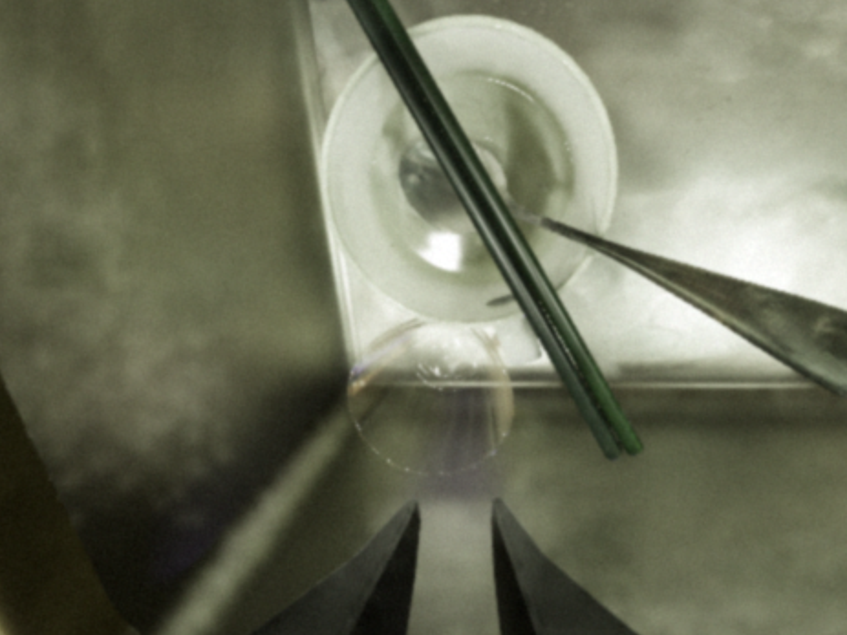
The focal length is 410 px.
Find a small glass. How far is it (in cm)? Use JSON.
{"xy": [394, 388], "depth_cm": 22.5}
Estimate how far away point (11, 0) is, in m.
0.098
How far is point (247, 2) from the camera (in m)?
0.178
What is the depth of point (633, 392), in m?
0.251
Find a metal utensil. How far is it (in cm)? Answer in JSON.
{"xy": [840, 359], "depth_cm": 10.8}
